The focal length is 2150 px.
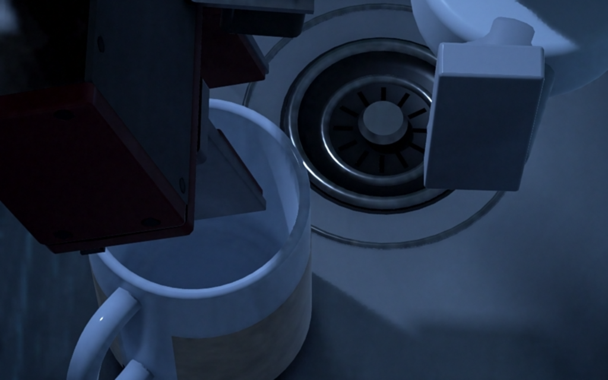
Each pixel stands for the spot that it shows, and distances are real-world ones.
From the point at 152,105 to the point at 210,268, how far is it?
258 mm

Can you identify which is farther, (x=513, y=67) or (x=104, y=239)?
(x=104, y=239)

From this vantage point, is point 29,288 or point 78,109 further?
point 29,288

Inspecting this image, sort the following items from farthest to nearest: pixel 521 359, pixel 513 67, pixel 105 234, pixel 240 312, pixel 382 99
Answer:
1. pixel 382 99
2. pixel 521 359
3. pixel 240 312
4. pixel 105 234
5. pixel 513 67

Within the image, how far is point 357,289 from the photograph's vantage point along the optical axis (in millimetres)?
828

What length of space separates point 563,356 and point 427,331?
2.05 inches

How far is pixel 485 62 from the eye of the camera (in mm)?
412

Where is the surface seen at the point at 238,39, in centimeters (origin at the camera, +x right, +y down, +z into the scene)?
(-2.1, -4.8, 68.3)

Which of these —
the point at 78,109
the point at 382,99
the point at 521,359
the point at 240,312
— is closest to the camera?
the point at 78,109

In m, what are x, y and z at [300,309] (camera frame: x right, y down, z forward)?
(-0.001, 0.043, 0.775)

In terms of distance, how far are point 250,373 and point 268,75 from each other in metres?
0.149

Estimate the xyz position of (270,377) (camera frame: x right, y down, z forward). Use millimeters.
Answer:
(-12, 69, 794)

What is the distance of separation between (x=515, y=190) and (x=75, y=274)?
401 millimetres

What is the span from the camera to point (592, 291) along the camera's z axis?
0.825 m

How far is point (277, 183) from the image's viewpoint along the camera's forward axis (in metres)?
0.775

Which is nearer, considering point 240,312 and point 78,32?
point 78,32

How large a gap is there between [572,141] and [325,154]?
0.099 meters

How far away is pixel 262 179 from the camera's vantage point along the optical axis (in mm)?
783

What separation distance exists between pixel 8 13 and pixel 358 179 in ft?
1.085

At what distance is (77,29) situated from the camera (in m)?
0.534

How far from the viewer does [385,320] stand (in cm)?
82.1

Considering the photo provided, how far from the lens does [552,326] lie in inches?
32.21

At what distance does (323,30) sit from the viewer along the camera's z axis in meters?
0.887
